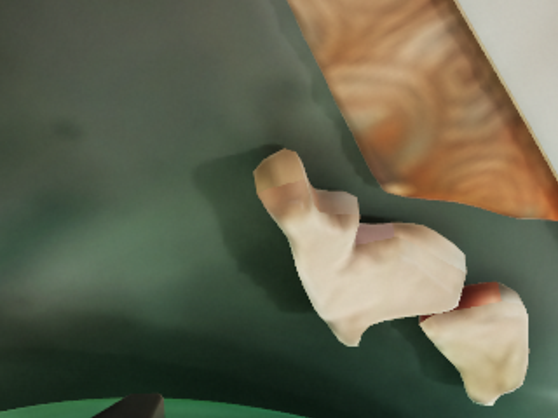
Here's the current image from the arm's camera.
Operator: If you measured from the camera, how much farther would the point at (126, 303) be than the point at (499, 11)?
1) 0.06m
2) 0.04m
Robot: 1
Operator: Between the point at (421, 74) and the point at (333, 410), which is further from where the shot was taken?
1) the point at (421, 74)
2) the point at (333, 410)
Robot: 2
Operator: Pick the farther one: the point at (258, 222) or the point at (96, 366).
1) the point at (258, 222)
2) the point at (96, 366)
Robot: 2
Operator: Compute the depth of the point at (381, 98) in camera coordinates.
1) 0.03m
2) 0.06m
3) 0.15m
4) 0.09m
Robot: 3
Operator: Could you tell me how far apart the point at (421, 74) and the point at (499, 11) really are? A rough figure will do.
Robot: 0.02m
